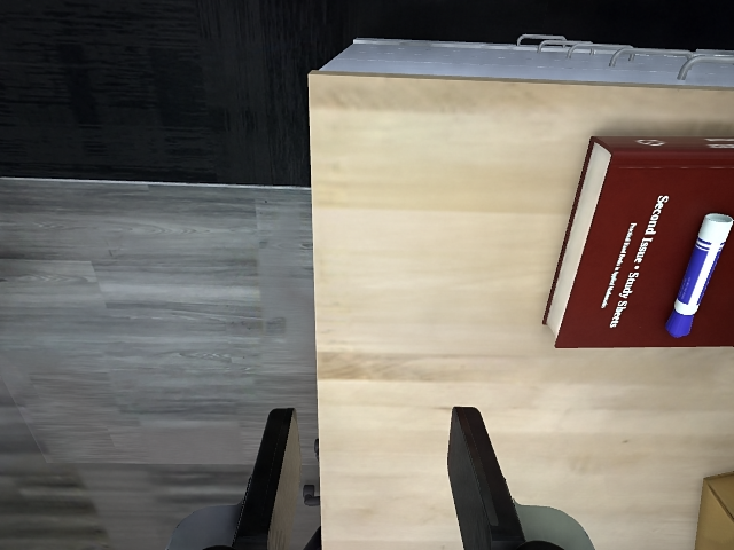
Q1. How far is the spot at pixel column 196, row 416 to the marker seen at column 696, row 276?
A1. Roughly 71.3 inches.

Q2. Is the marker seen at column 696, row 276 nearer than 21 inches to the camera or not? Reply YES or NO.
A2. YES.

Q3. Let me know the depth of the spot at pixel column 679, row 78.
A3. Roughly 16.5 inches.

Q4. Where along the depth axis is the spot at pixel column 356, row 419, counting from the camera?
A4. Roughly 20.9 inches.

